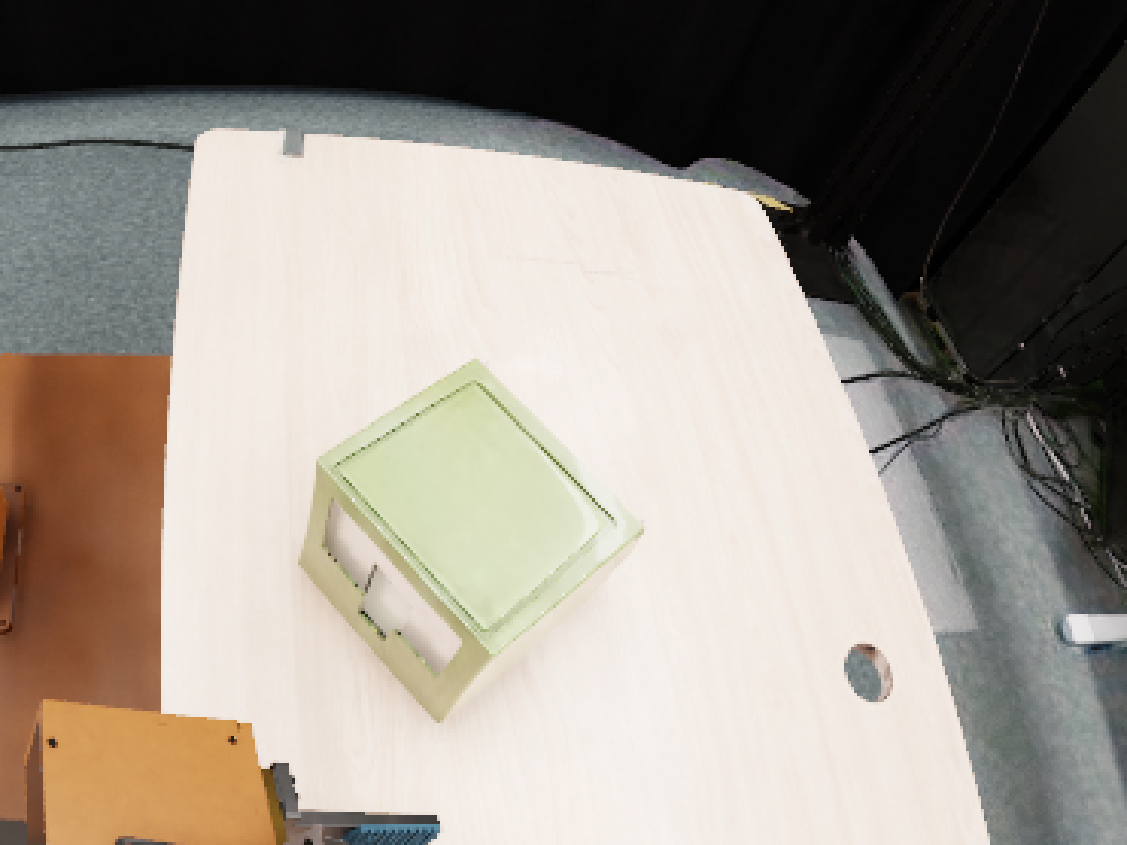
What would you say the width of the green box @ (x=487, y=515) is? -> 0.170 metres
The green box @ (x=487, y=515) — depth? -> 0.458 metres
